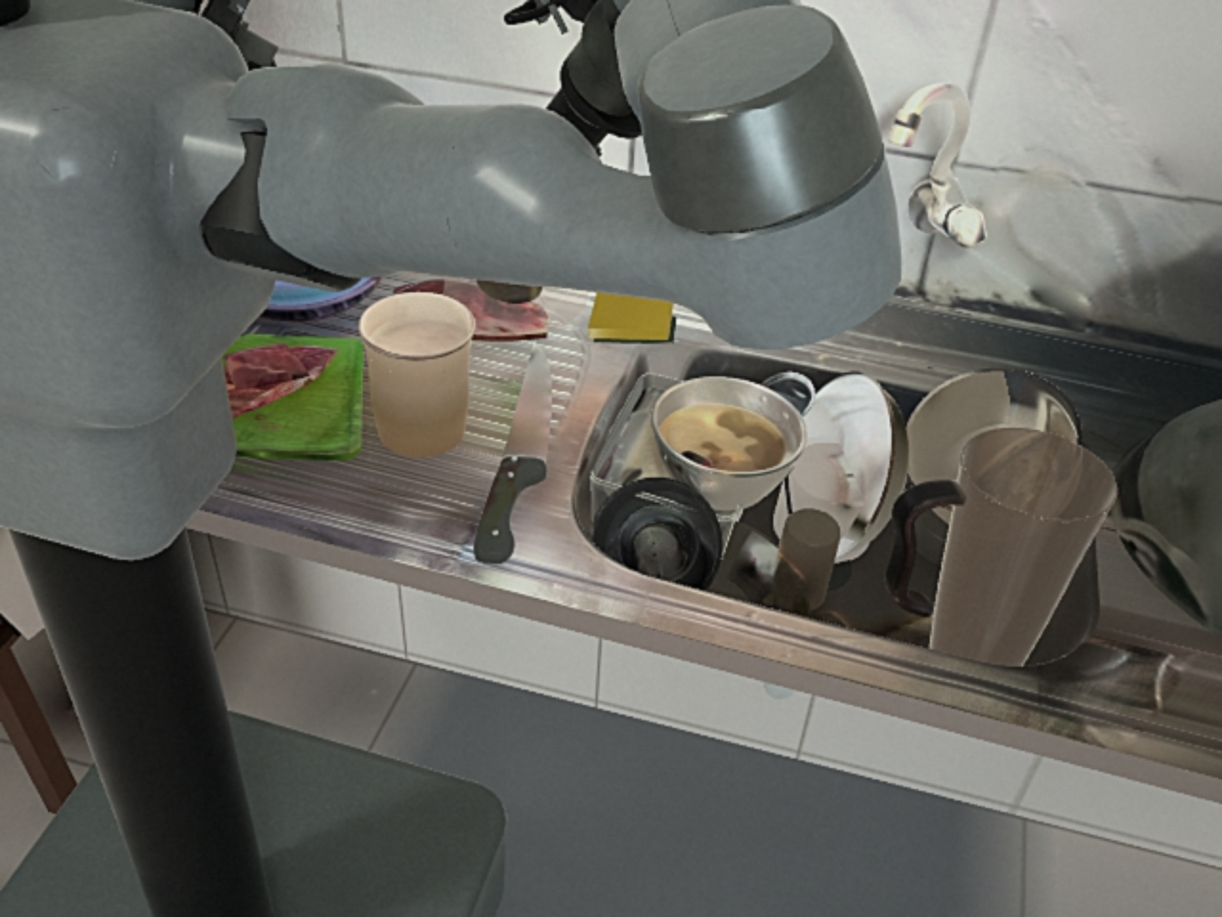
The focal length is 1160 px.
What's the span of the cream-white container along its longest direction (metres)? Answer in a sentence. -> I'd say 0.16 m.
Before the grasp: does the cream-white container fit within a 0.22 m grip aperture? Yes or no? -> Yes
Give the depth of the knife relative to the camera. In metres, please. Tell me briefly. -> Looks like 1.23 m.
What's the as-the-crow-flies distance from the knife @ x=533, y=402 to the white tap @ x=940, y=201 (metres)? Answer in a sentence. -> I'd say 0.48 m.
